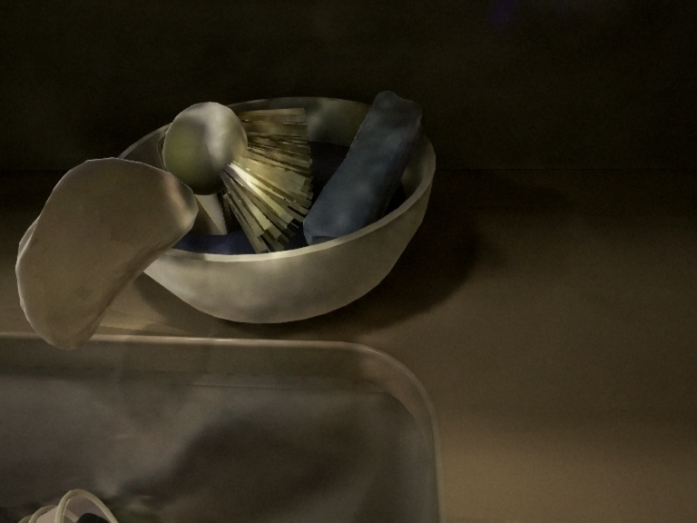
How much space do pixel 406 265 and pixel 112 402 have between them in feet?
0.466

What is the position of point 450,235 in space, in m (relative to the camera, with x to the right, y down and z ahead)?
(0.049, -0.012, 0.218)

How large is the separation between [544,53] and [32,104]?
28.2 centimetres

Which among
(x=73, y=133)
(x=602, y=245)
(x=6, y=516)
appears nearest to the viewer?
(x=602, y=245)

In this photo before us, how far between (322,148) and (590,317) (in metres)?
0.139

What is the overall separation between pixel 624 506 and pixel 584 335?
0.061 meters

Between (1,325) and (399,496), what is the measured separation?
200 mm

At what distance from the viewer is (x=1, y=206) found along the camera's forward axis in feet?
0.845

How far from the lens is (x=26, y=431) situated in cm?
22.0

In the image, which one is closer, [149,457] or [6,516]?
[149,457]

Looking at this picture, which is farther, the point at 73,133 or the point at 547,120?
the point at 73,133

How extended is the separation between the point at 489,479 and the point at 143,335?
13.4 cm

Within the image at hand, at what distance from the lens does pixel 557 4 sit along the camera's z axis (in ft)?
0.683

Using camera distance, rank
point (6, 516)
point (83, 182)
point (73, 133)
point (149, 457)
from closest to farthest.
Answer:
point (83, 182), point (149, 457), point (73, 133), point (6, 516)

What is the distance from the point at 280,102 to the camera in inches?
8.77

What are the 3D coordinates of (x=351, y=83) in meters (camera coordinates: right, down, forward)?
(0.002, -0.094, 0.239)

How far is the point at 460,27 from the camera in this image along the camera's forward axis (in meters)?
0.218

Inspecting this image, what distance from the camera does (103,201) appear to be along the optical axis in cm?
8.9

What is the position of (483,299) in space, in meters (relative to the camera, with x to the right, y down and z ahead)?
(0.055, 0.015, 0.184)

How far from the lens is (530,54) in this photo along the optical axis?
0.732 feet

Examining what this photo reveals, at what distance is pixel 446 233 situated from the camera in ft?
0.719

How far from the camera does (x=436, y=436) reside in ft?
0.460

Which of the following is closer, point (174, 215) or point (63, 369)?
point (174, 215)
